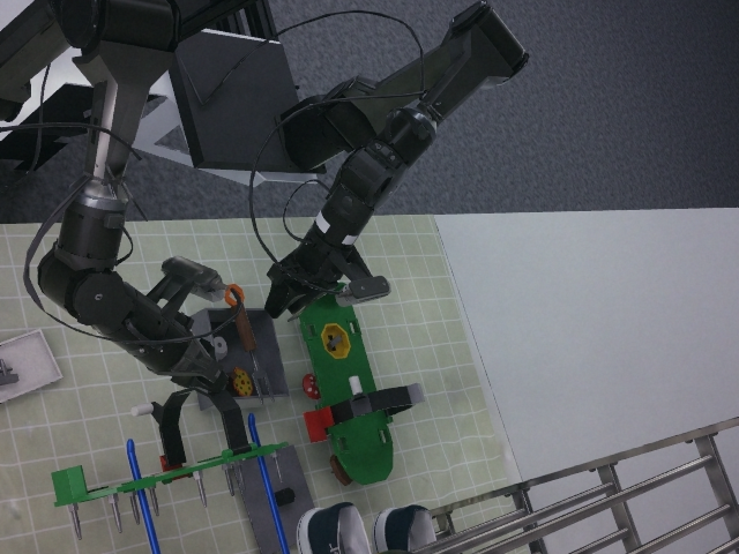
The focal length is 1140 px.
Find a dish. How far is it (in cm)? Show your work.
Pixel: (30, 372)
Edges: (11, 339), (32, 391)
Apparent size = sqrt((32 - 11)^2 + (391 - 339)^2) = 56 px
Actual size ≈ 6.5 cm
Distance from the camera = focal length * actual size / apparent size = 1140 * 6.5 / 56 = 132.3 cm
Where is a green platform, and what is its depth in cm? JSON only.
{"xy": [74, 484], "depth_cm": 113.6}
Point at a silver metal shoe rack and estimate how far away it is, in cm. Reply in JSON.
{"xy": [604, 469], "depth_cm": 142.5}
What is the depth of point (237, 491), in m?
1.467
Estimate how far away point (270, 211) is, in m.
2.788
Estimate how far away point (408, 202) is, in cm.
318.1
